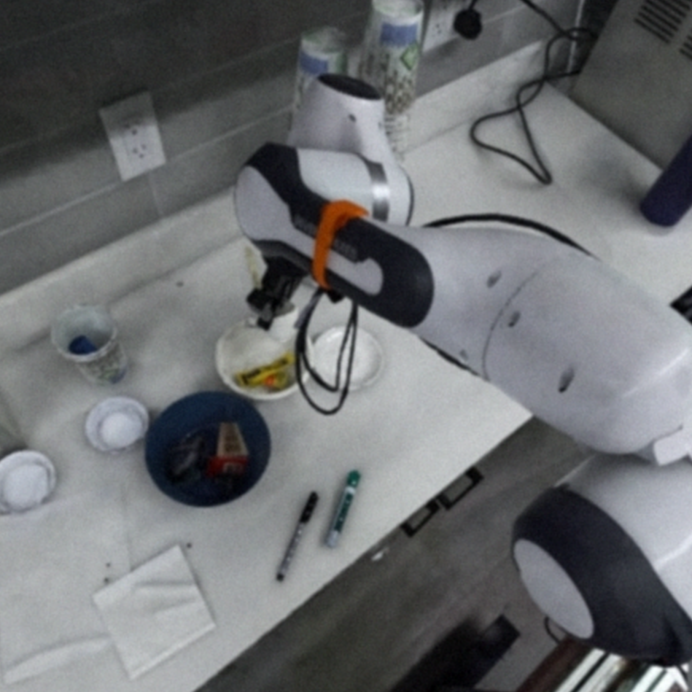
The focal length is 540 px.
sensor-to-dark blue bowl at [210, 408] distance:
811 mm.
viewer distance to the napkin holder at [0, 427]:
715 mm.
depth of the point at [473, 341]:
384 mm.
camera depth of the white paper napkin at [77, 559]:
706 mm.
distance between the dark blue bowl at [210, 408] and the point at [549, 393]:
582 mm.
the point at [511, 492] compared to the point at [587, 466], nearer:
The point at [587, 466].
